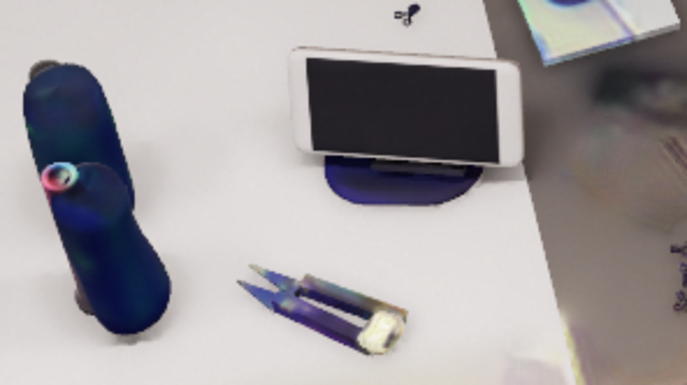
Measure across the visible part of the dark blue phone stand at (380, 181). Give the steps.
True size ~ 7.9 cm
Edges: (325, 178), (470, 188)
Size in the image = sqrt((470 - 325)**2 + (188 - 178)**2) = 145 px
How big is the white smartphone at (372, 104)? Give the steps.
True size ~ 12.5 cm
Edges: (290, 99), (524, 114)
Size in the image = sqrt((524 - 290)**2 + (114 - 99)**2) = 234 px
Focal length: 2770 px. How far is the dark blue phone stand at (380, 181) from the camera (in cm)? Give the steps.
Depth = focal length * true size / size in the image = 2770 * 7.9 / 145 = 150.9 cm
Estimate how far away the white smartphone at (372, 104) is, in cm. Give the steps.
Depth = focal length * true size / size in the image = 2770 * 12.5 / 234 = 148.0 cm
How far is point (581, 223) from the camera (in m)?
1.46
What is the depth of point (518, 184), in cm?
147.4
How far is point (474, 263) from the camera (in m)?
1.45
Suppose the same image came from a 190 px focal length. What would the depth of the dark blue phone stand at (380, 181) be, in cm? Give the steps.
Depth = focal length * true size / size in the image = 190 * 7.9 / 145 = 10.4 cm
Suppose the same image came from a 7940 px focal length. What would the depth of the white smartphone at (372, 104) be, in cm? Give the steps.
Depth = focal length * true size / size in the image = 7940 * 12.5 / 234 = 424.1 cm
